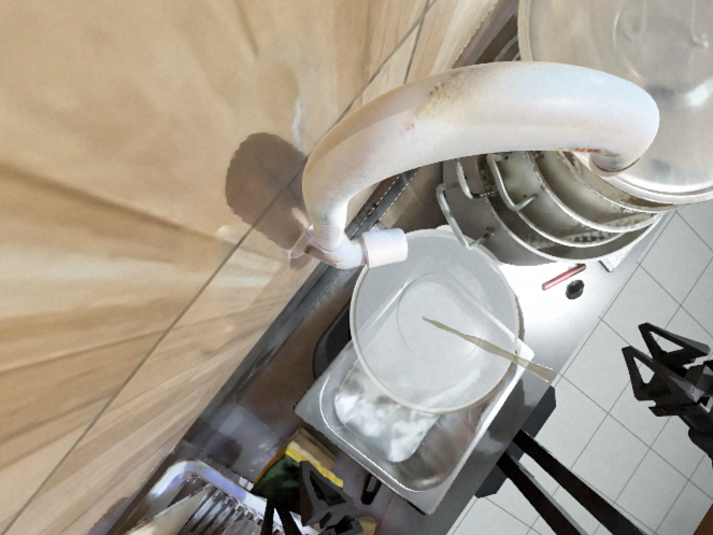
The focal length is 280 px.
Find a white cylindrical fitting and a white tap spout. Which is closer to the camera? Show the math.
White cylindrical fitting: at (393, 249), depth: about 28.4 cm
White tap spout: at (539, 92), depth: about 7.4 cm
Depths: 7.4 < 28.4
Closer: white tap spout
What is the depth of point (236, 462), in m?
0.523
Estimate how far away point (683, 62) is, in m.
0.342
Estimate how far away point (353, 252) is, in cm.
28.1
